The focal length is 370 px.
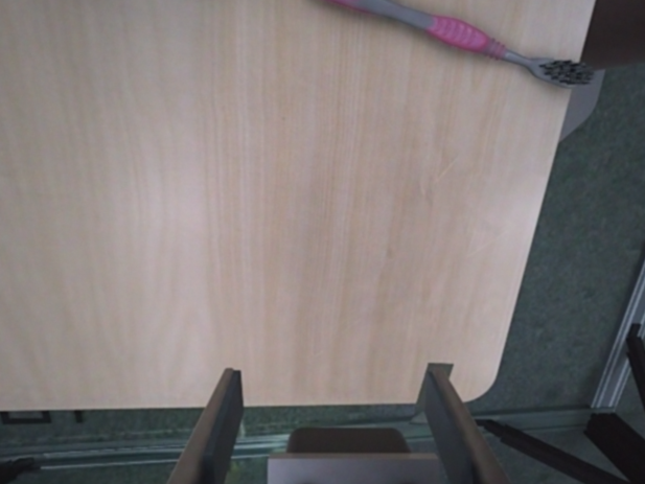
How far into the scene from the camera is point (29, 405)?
10.51 inches

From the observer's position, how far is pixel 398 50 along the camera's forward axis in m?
0.219

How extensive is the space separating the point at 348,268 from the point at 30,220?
0.668ft

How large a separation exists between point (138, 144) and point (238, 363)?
16.5 centimetres

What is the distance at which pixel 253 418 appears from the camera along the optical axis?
3.332 feet

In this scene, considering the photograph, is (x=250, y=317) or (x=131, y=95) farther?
(x=250, y=317)

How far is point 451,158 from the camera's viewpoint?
0.795 ft

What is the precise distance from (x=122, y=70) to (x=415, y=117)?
173 millimetres

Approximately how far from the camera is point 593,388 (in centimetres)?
110.5

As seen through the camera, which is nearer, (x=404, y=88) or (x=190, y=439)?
(x=190, y=439)

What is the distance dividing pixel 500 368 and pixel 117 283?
3.557ft

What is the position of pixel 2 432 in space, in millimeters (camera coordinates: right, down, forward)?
(-827, 492, 947)

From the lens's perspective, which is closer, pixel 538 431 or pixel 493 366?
pixel 493 366

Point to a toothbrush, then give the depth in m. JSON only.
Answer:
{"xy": [489, 48], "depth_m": 0.214}

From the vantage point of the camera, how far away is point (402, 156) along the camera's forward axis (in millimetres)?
239

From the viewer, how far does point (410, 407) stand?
3.478ft

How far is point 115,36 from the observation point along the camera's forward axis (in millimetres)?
202

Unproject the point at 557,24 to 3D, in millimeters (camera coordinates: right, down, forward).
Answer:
(142, -131, 224)
